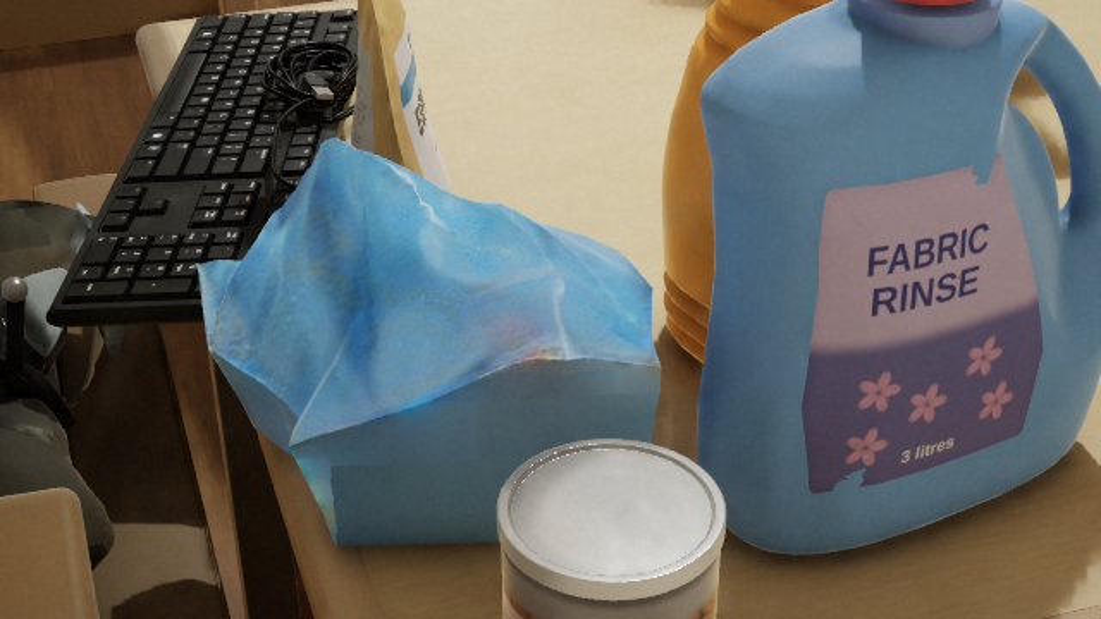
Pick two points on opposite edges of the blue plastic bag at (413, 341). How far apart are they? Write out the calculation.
Physical span: about 19.0 cm
Edge pixels: (270, 439), (575, 232)
Apparent span = sqrt((575 - 270)^2 + (439 - 232)^2) = 369 px
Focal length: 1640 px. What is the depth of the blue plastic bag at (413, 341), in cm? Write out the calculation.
Depth = focal length * physical span / apparent span = 1640 * 19.0 / 369 = 84.4 cm
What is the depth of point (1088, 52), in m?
1.294
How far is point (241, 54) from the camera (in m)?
1.237
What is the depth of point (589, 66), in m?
1.277
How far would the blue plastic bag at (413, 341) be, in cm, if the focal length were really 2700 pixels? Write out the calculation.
Depth = focal length * physical span / apparent span = 2700 * 19.0 / 369 = 139.0 cm
